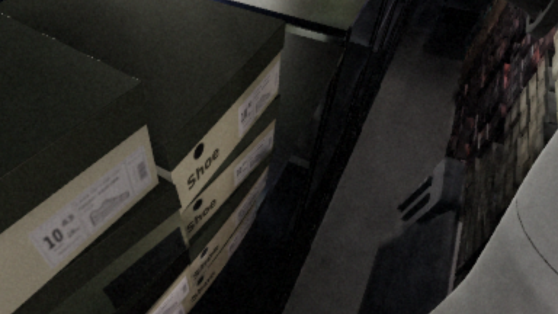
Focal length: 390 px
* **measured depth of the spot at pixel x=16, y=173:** 19.6 centimetres
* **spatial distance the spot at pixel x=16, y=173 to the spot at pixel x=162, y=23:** 27.4 centimetres
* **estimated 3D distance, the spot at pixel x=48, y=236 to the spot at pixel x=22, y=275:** 3.1 centimetres
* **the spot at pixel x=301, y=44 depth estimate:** 121.8 centimetres
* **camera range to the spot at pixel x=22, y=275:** 23.8 centimetres
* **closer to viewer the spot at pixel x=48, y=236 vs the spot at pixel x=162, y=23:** the spot at pixel x=48, y=236
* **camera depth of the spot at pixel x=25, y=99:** 23.0 centimetres
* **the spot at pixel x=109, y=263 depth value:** 31.3 centimetres
